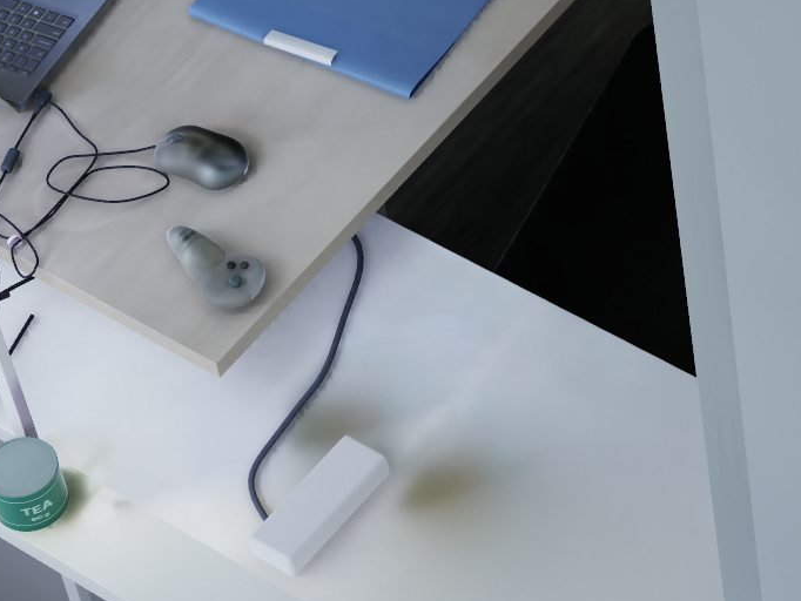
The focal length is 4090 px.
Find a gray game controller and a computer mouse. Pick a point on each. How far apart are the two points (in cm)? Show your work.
Gray game controller: pixel (207, 262), depth ≈ 449.1 cm
Computer mouse: pixel (195, 152), depth ≈ 460.1 cm
Offset in the image plane ≈ 12.7 cm
Depth offset = 460.1 − 449.1 = 11.0 cm
Distance = √(offset in the image plane² + depth offset²) = √(12.7² + 11.0²) = 16.8 cm
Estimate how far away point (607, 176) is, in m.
5.094
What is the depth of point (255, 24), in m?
4.752
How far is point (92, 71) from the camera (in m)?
4.754
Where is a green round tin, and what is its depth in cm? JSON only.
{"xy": [51, 507], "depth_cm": 442.7}
